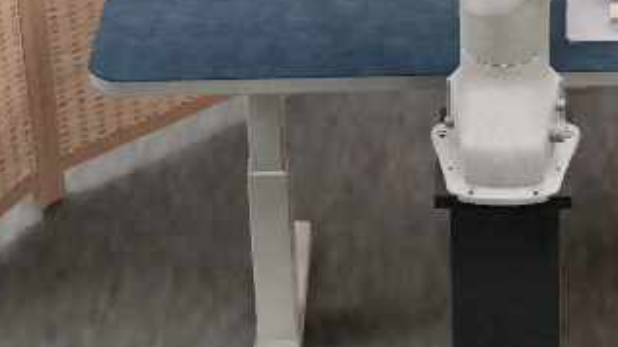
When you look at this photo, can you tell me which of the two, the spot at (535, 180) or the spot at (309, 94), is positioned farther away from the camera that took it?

The spot at (309, 94) is further away.

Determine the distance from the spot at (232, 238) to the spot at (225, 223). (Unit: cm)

Around 5 centimeters, point to point.

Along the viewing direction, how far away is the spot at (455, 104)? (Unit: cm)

Depth: 379 centimeters.

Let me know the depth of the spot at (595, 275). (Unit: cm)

The depth is 484 centimeters.

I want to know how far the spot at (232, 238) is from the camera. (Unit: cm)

497 centimeters.

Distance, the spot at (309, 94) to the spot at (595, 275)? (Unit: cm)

About 72 centimeters, straight-line.

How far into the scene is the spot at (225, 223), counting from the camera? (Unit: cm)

Around 501 centimeters.

